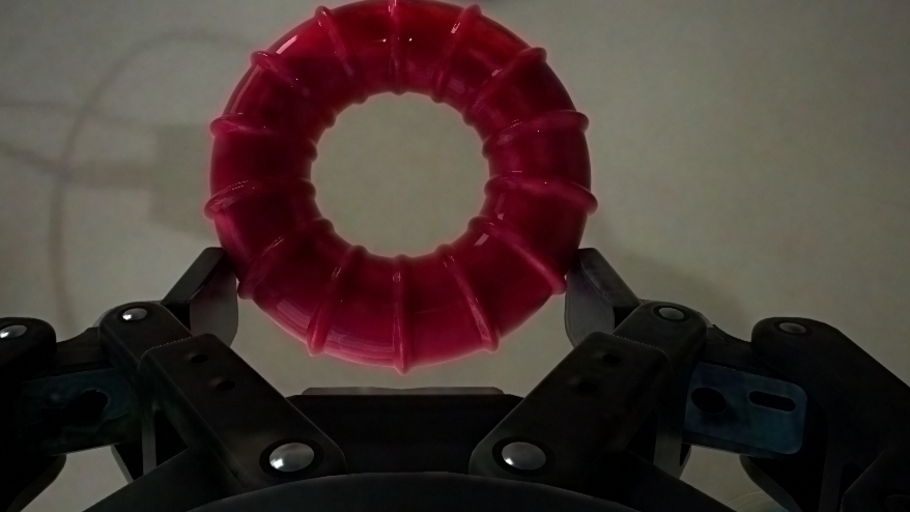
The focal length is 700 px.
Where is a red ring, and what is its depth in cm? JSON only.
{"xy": [394, 52], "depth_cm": 17.1}
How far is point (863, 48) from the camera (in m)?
0.340
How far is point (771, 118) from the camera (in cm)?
32.9
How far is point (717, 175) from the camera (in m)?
0.320
